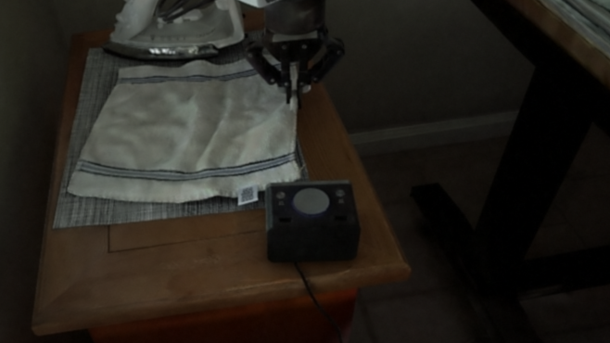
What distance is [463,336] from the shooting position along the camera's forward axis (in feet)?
4.18

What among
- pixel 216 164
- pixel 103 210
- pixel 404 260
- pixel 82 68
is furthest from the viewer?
pixel 82 68

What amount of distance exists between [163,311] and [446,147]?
1.33 meters

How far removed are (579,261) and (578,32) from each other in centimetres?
66.4

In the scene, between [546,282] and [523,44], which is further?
[546,282]

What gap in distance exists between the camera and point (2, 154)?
2.489 ft

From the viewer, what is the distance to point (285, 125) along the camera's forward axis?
74.3cm

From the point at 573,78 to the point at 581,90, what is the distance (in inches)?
0.92

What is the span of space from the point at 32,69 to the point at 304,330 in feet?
2.26

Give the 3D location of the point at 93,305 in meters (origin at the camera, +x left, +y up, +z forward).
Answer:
(0.232, -0.147, 0.570)

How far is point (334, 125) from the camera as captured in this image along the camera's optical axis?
0.81 metres

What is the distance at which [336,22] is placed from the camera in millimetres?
1445

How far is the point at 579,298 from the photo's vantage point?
4.479 feet

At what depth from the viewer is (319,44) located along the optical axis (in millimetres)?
714

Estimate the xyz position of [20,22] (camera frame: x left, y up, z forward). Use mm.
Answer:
(511, 268, 950)

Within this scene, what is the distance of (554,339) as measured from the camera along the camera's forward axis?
1.28 m

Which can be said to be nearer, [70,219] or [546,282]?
[70,219]

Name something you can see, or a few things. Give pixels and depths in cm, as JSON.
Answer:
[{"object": "white striped cloth towel", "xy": [129, 156], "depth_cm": 74.5}, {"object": "black alarm clock", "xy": [298, 218], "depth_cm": 58.8}]
